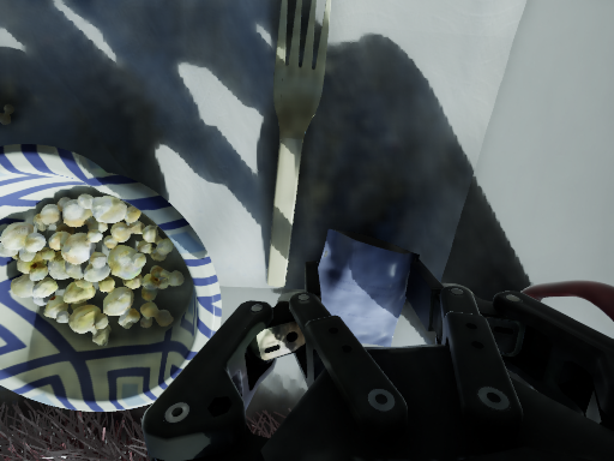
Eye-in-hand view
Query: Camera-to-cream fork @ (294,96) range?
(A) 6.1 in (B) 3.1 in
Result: A
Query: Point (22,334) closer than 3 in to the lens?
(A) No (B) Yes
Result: A
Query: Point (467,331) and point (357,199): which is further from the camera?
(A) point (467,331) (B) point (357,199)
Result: B
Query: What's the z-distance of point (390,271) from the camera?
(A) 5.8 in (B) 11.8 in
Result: A
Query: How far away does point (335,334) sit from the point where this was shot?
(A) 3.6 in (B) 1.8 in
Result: A
